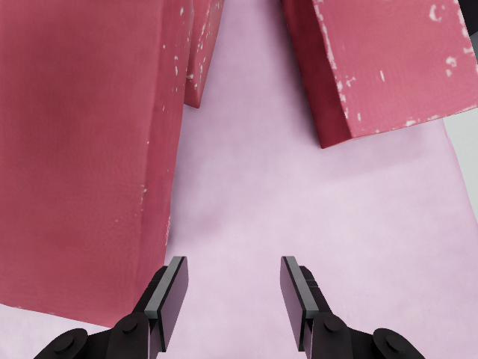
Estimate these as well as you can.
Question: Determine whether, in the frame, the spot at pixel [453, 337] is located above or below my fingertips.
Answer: below

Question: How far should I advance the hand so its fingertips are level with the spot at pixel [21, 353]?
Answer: roughly 5.2 cm

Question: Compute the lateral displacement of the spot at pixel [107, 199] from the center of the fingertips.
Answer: 8.1 cm to the left

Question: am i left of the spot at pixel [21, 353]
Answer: no

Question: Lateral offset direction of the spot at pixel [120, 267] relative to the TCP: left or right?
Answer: left

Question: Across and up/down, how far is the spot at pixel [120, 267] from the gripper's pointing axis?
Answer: 7.9 cm to the left, 1.2 cm down

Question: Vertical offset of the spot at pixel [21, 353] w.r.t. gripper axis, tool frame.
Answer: 14.1 cm down

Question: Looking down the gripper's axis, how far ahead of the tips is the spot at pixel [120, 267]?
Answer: roughly 1.9 cm

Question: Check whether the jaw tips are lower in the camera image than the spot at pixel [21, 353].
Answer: no

